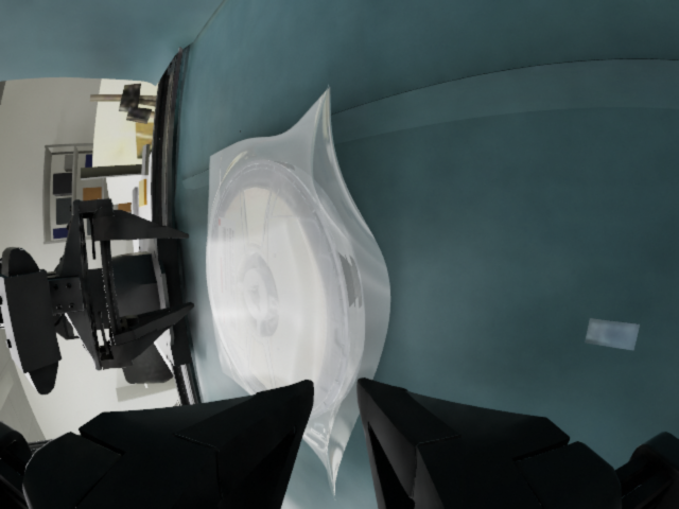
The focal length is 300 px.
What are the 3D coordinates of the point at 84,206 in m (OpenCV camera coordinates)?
(-0.210, -0.040, 0.183)

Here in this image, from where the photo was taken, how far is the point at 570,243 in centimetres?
7.4

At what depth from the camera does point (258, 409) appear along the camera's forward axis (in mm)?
60

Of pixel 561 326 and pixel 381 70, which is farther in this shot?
pixel 381 70

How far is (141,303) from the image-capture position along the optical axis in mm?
340

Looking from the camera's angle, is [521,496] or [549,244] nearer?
[521,496]

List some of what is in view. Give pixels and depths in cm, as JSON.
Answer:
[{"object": "plastic bag", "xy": [305, 247], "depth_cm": 14.0}]

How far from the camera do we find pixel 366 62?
124 mm

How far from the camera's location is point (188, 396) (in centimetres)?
53.6

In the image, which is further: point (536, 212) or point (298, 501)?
point (298, 501)

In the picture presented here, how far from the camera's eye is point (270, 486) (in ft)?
0.20

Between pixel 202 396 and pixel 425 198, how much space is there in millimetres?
469

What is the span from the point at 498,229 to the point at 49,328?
23.1 cm

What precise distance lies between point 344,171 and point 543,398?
0.13 metres

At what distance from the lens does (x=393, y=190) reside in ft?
0.40

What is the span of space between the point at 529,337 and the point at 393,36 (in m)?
0.14

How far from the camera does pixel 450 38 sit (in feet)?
0.30

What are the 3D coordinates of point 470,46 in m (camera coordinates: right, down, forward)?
(0.050, -0.079, 0.087)
